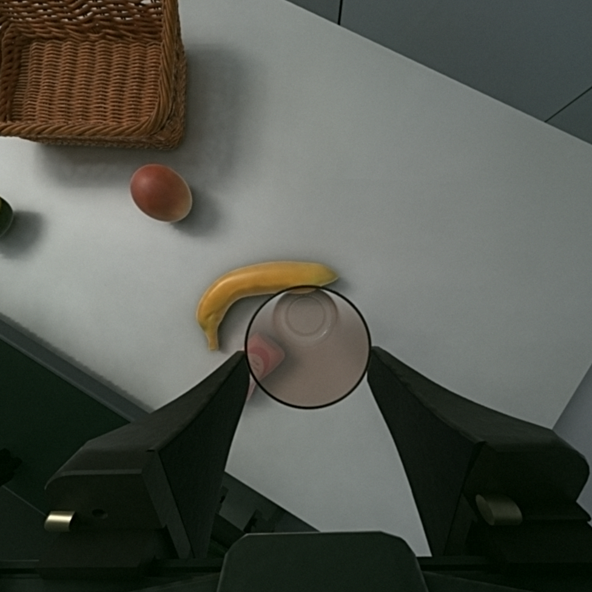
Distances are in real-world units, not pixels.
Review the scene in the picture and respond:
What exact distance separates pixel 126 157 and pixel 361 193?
1.093 ft

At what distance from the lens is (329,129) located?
26.8 centimetres

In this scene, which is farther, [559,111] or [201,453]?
[559,111]

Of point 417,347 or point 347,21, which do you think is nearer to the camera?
point 417,347

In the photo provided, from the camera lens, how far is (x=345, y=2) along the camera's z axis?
35.0 centimetres

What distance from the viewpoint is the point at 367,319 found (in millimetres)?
267

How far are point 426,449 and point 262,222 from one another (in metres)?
0.273

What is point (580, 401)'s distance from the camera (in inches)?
11.99

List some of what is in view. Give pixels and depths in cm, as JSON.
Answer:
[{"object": "clear brown cup", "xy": [289, 344], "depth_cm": 20.0}, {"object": "brown wicker basket", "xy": [41, 43], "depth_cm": 27.3}, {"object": "red peach", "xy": [169, 195], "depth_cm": 23.3}, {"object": "yellow banana", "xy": [244, 276], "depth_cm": 23.8}]

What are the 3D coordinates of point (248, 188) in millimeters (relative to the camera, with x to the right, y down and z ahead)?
(-64, -147, 276)

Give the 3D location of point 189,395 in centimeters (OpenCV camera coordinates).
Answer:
(-3.9, 3.6, 7.7)

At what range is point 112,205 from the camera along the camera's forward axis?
291 mm

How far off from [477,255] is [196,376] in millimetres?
403

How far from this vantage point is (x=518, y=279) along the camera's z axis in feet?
0.829

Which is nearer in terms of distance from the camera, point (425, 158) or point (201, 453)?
point (201, 453)

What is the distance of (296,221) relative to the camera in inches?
10.71

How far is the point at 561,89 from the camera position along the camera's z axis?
0.923ft

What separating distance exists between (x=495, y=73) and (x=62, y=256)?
2.329 ft
